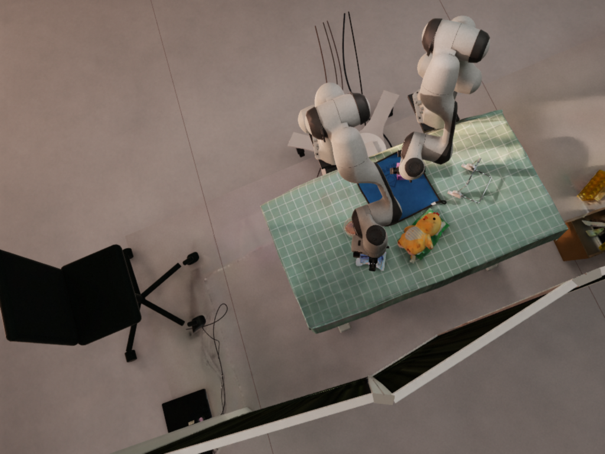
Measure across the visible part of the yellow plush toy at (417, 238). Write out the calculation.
Real size ≈ 19.1 cm
Endpoints: (404, 249), (441, 220)
Size in pixels = √((441 − 404)² + (249 − 220)²) = 47 px
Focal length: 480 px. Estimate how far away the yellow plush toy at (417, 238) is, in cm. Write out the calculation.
Depth = focal length × real size / size in pixels = 480 × 19.1 / 47 = 195.1 cm
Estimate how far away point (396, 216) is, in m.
1.720
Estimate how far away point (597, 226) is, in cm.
256.7
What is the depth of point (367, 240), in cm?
166.9
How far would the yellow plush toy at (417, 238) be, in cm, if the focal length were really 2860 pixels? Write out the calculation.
Depth = focal length × real size / size in pixels = 2860 × 19.1 / 47 = 1162.3 cm
